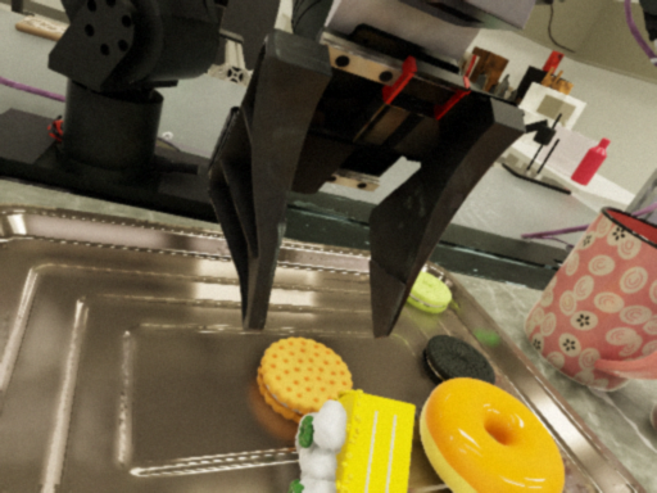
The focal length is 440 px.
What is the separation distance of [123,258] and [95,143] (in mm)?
95

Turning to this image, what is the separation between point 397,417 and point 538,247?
48.0cm

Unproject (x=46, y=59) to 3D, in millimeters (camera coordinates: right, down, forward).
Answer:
(-337, -224, 530)

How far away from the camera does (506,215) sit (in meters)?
0.659

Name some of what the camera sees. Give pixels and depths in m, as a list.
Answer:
- orange donut (471,457): 0.192 m

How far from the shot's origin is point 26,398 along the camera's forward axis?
17.1cm

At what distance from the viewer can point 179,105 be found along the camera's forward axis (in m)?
0.556

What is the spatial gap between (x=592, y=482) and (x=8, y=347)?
29.8cm

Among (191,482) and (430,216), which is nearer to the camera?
(191,482)

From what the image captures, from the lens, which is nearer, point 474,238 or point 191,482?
point 191,482

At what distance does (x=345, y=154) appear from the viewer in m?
0.219

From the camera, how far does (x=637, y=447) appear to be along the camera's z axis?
28.7 cm

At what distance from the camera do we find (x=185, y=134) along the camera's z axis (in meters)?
0.481

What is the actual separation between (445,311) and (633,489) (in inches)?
6.05

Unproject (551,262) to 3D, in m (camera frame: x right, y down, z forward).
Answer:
(0.273, 0.020, 0.543)

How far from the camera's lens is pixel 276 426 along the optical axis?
0.655ft

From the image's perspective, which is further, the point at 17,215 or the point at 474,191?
the point at 474,191

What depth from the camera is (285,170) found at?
0.578 feet
